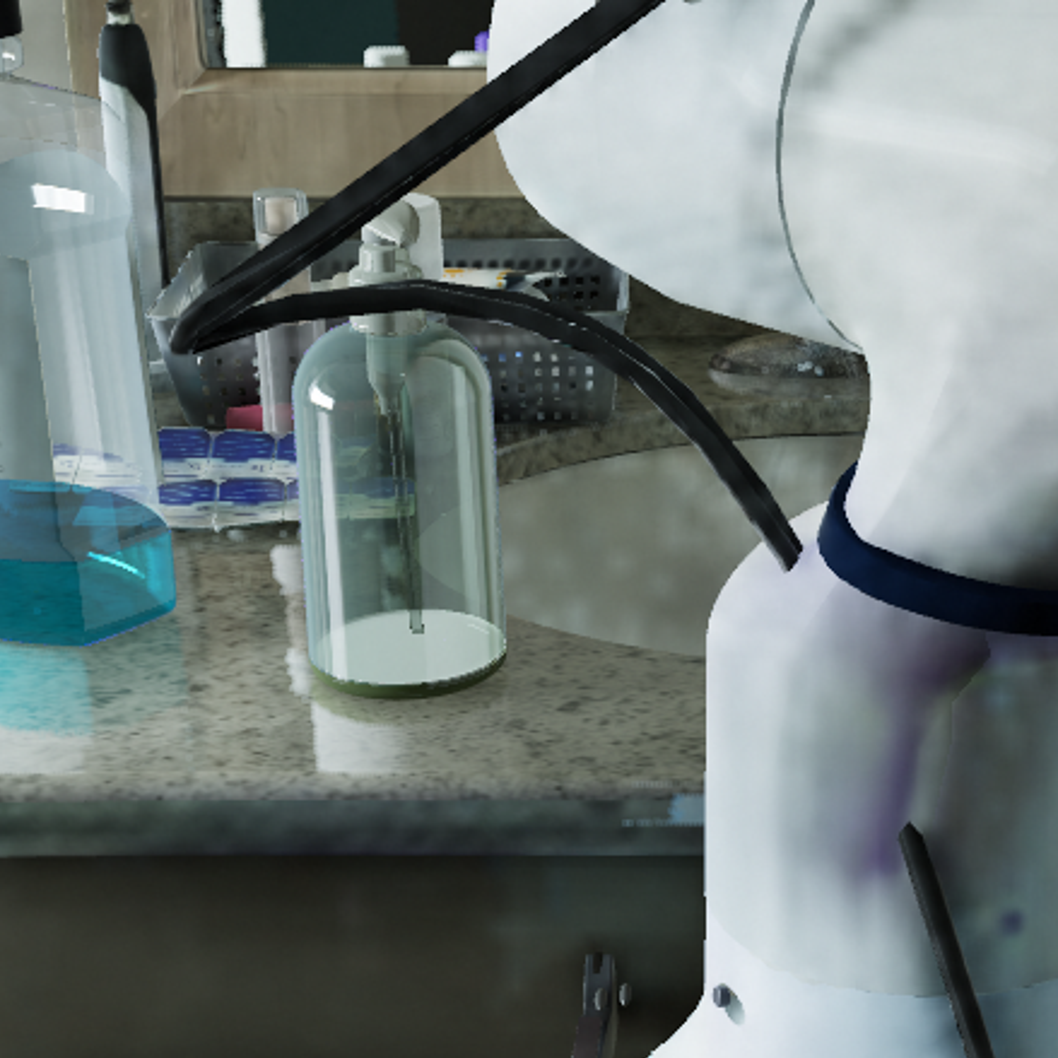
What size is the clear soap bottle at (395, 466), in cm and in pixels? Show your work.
True size ≈ 13.2 cm
Edge pixels: (388, 335), (410, 698)
Size in the image = √((410 - 388)² + (698 - 335)²) = 364 px
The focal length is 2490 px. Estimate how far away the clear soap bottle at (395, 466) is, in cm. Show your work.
Depth = focal length × true size / size in the image = 2490 × 13.2 / 364 = 90.3 cm
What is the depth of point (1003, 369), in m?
0.495
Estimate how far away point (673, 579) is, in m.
1.279
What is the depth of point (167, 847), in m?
0.859
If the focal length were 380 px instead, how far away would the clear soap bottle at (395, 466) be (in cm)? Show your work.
Depth = focal length × true size / size in the image = 380 × 13.2 / 364 = 13.8 cm
